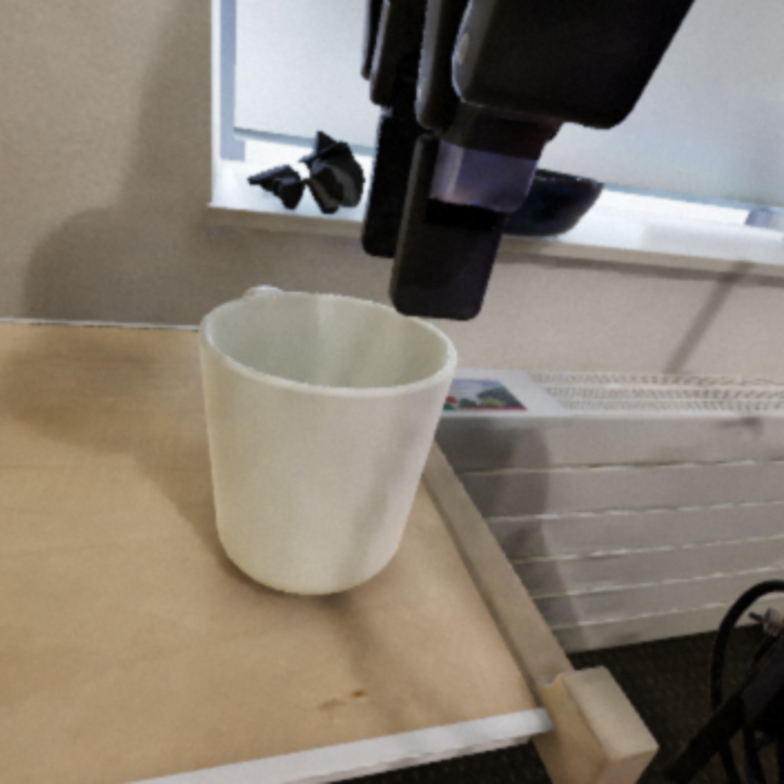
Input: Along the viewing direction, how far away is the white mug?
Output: Approx. 16.1 cm.
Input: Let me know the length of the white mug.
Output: Approx. 12.1 cm.
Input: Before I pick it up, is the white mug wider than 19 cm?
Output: Nope.
